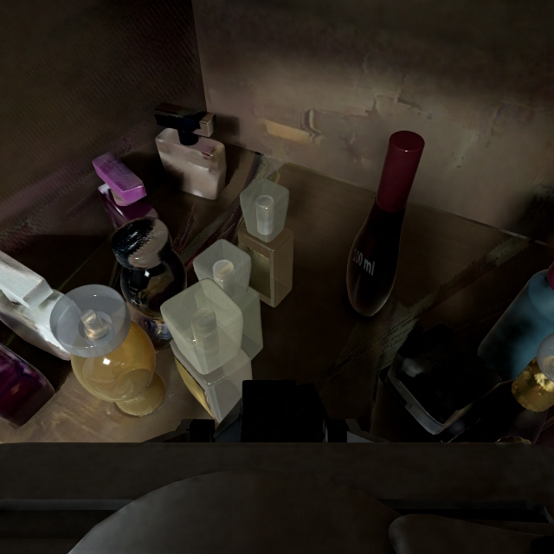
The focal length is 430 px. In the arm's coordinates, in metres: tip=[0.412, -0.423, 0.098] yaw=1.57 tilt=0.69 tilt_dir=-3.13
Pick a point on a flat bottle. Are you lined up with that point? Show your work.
Flat bottle: at (177, 151)
Spot straight below the gripper: (270, 450)
Gap right in the picture: about -0.112 m
Gap up in the picture: about 0.349 m
Picture right, in the arm's axes = (cos(yaw), sin(yaw)) = (cos(1.57), sin(1.57)) = (0.001, 1.000)
Picture up, in the arm's axes = (-sin(yaw), cos(yaw)) = (-1.000, 0.001)
Move = gap right * picture right + gap up * picture up = -0.112 * (0.001, 1.000) + 0.349 * (-1.000, 0.001) = (-0.349, -0.112) m
Target = tip + move = (0.412, -0.423) + (-0.349, -0.112) = (0.063, -0.535) m
Length of the move = sqrt((-0.349)^2 + (-0.112)^2) = 0.367 m
Lined up (within 0.02 m)? 0.367 >= 0.02, so no
